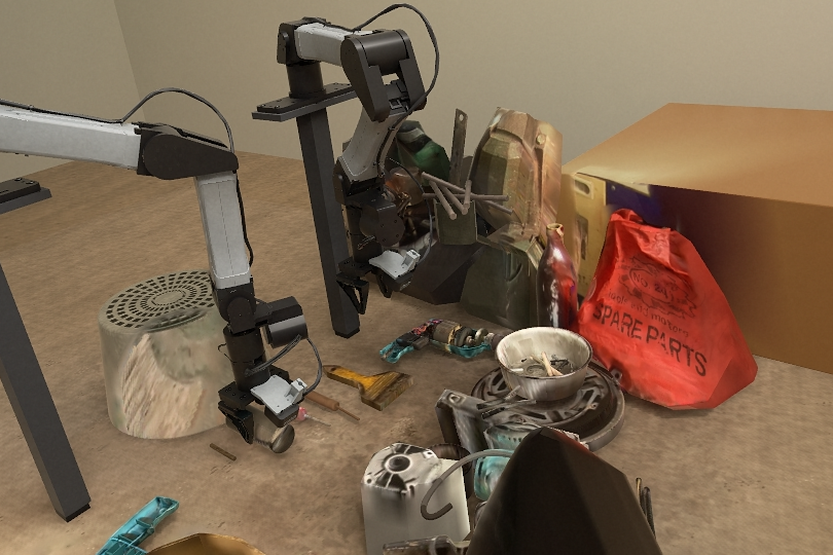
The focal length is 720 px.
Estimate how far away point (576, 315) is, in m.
1.34
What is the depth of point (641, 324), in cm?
124.9
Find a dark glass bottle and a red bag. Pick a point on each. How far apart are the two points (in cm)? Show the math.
Dark glass bottle: at (555, 287), depth ≈ 130.1 cm
Red bag: at (673, 305), depth ≈ 125.0 cm
Gap across the image ≈ 19.7 cm
Depth gap = 130.1 - 125.0 = 5.1 cm
Straight-line distance = √(gap across the image² + depth gap²) = √(19.7² + 5.1²) = 20.3 cm
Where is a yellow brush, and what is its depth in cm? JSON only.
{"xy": [376, 392], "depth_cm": 129.9}
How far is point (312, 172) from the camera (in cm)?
137.6
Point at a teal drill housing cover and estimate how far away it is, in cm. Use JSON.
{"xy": [127, 546], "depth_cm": 100.4}
